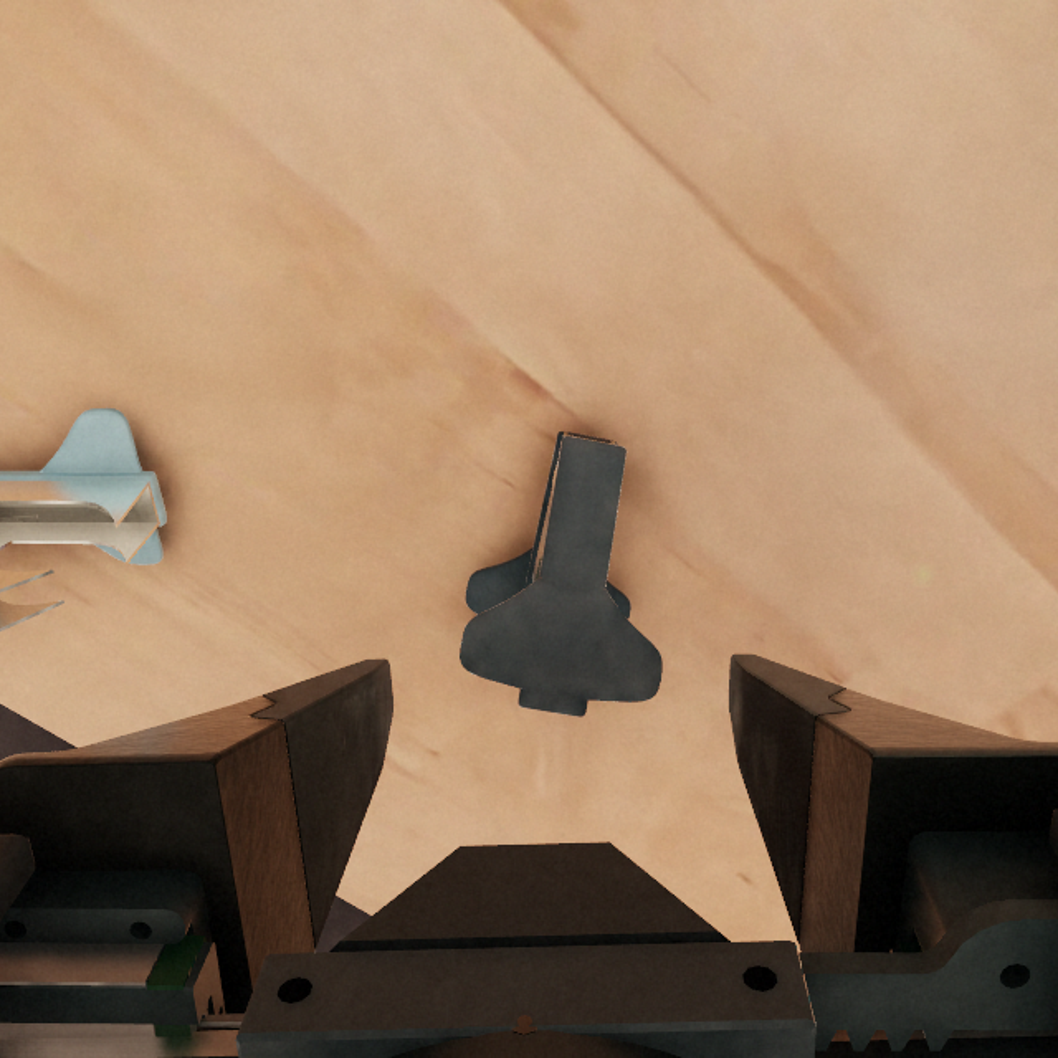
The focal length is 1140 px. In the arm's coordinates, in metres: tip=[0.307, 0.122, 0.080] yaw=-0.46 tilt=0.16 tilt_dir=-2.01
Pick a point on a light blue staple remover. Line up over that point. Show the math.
Light blue staple remover: pixel (85, 498)
Spot straight below the gripper: (566, 653)
Error right in the picture ≈ -0.094 m
Error up in the picture ≈ 0.017 m
Picture right, in the arm's axes = (cos(yaw), sin(yaw)) = (cos(-0.46), sin(-0.46)) = (0.896, -0.444)
Picture up, in the arm's axes = (-sin(yaw), cos(yaw)) = (0.444, 0.896)
Move = error right × picture right + error up × picture up = -0.094 × (0.896, -0.444) + 0.017 × (0.444, 0.896) = (-0.077, 0.057) m
Target = tip + move = (0.307, 0.122) + (-0.077, 0.057) = (0.230, 0.179) m
Length of the move = √((-0.077)² + 0.057²) = 0.096 m
Already lined up (within 0.02 m)? 0.096 ≥ 0.02, so no
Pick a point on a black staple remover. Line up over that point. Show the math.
Black staple remover: pixel (587, 635)
Spot straight below the gripper: (566, 653)
Error right in the picture ≈ 0.004 m
Error up in the picture ≈ 0.002 m
Picture right, in the arm's axes = (cos(yaw), sin(yaw)) = (cos(-0.46), sin(-0.46)) = (0.896, -0.444)
Picture up, in the arm's axes = (-sin(yaw), cos(yaw)) = (0.444, 0.896)
Move = error right × picture right + error up × picture up = 0.004 × (0.896, -0.444) + 0.002 × (0.444, 0.896) = (0.004, 0.000) m
Target = tip + move = (0.307, 0.122) + (0.004, 0.000) = (0.311, 0.122) m
Length of the move = √(0.004² + 0.000²) = 0.004 m
Already lined up (within 0.02 m)? 0.004 < 0.02, so yes
